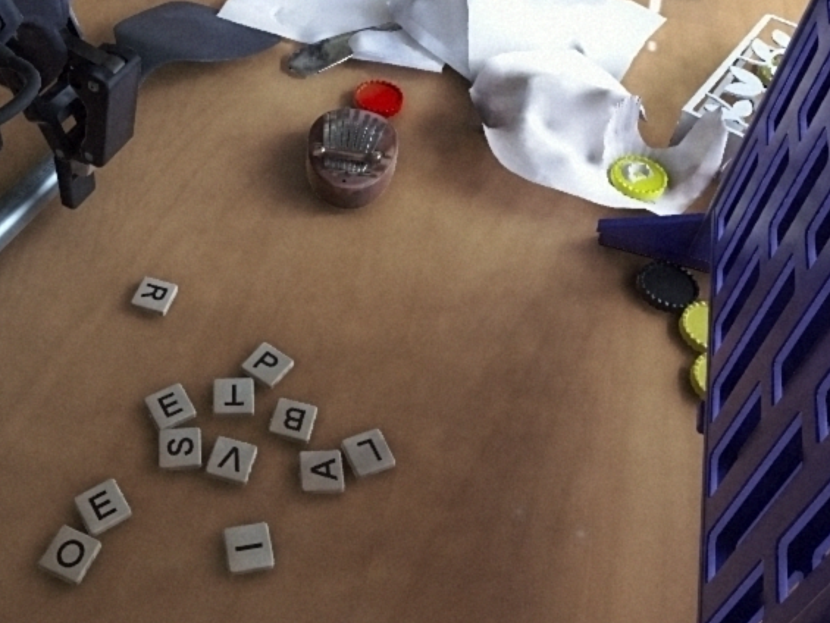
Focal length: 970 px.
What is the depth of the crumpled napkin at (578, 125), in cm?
56.5
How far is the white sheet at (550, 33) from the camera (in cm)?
65.1
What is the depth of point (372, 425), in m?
0.445
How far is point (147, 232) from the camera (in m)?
0.525
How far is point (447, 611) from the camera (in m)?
0.386
